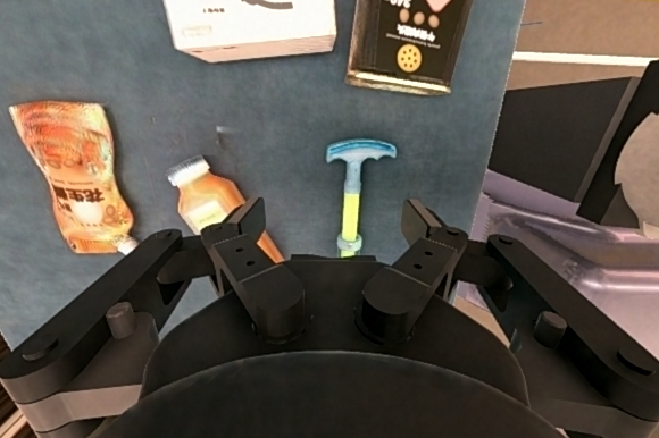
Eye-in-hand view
the white box at column 265, row 5 alignment move from the gripper axis (cm) ... 5 to the left and 13 up
three-part fingertip move to the orange spout pouch at column 84, row 134 (cm) ... 26 to the left, 3 up and 11 forward
the spot at column 123, row 75 left-right relation to gripper ... left
the white box at column 265, row 5 along-axis offset from the jaw tips (cm) ... 7
tool tip to the spot at column 156, row 40 (cm) ... 25
